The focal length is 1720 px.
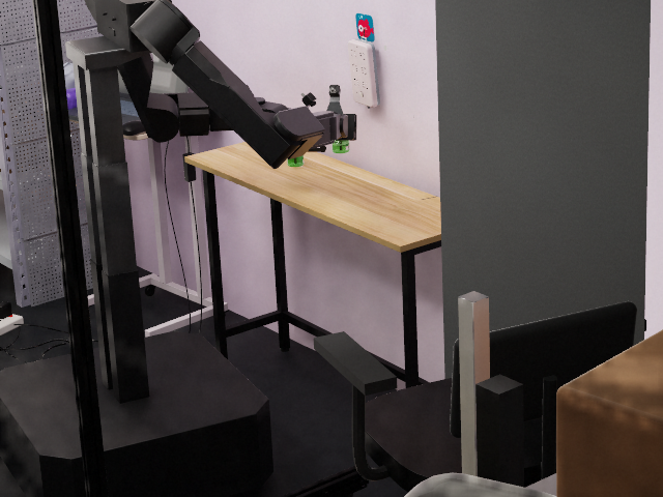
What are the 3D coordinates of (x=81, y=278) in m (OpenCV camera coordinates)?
(-0.519, 0.061, 3.558)

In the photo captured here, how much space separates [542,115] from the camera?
3.567 m

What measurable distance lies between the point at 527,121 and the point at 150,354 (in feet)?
4.934

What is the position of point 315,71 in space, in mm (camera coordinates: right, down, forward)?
(-45, -496, 4822)

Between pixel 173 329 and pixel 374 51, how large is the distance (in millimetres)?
1250

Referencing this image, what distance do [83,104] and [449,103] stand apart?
96.2 centimetres

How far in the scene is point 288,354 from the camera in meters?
5.225

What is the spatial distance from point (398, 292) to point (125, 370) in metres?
0.859

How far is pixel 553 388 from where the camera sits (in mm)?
3337

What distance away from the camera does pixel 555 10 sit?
345.8 centimetres

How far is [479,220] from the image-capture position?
12.510 feet

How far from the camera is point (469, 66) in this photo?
3707 mm

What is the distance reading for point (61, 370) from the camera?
460.1 cm

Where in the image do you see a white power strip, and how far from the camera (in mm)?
[361,74], 4597 mm

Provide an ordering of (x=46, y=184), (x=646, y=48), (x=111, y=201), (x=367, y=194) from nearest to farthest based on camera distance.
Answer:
(x=646, y=48) → (x=111, y=201) → (x=367, y=194) → (x=46, y=184)

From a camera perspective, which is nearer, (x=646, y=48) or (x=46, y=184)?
(x=646, y=48)

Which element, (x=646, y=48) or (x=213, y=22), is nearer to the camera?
(x=646, y=48)

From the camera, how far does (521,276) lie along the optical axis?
3748 millimetres
